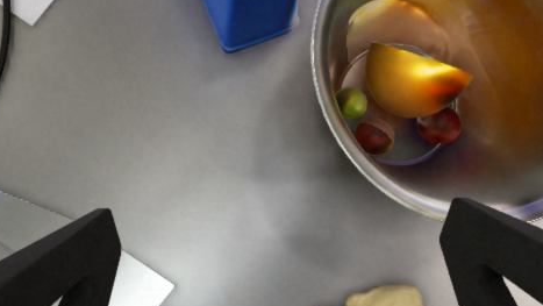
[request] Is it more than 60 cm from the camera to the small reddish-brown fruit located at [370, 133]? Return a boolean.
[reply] false
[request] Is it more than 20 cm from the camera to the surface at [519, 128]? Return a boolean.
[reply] true
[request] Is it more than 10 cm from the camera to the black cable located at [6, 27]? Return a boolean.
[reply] true
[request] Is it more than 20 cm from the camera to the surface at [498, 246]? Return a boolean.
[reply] false
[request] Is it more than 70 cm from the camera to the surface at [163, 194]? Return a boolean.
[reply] false
